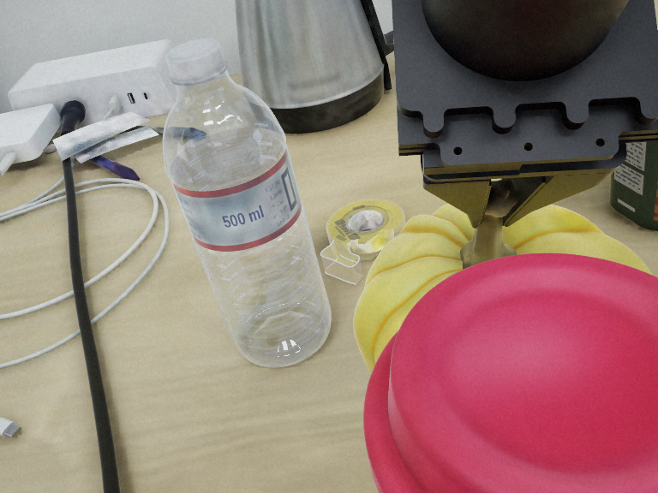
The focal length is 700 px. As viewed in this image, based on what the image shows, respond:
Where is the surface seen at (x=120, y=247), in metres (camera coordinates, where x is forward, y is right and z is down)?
(0.571, -0.170, 0.001)

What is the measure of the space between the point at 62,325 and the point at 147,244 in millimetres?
98

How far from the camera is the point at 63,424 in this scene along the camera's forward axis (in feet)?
1.394

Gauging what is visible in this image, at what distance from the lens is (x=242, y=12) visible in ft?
2.066

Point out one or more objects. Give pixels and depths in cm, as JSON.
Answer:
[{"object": "clear plastic water bottle", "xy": [276, 316], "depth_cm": 39.6}, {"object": "white charging cable", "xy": [135, 182], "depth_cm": 64.2}, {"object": "black cord", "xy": [104, 432], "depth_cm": 39.2}, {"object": "yellow tape dispenser", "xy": [343, 228], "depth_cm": 49.8}, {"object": "thin white cable", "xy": [151, 265], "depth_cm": 53.6}]

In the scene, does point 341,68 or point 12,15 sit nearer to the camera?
point 341,68

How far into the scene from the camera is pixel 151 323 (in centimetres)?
48.6

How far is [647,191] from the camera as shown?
443mm

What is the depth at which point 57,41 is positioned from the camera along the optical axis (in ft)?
2.926

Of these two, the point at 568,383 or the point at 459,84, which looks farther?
the point at 459,84

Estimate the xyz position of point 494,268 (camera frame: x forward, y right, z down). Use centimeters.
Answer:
(18.5, 4.4, 0.6)

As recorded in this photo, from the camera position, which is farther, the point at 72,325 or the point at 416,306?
the point at 72,325

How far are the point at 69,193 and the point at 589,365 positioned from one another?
0.556m

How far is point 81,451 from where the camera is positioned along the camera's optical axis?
0.405 metres

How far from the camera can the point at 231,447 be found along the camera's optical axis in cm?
38.6

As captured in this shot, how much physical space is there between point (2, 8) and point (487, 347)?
2.904ft

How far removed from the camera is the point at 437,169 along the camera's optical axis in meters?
0.211

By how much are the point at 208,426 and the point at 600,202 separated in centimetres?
30.9
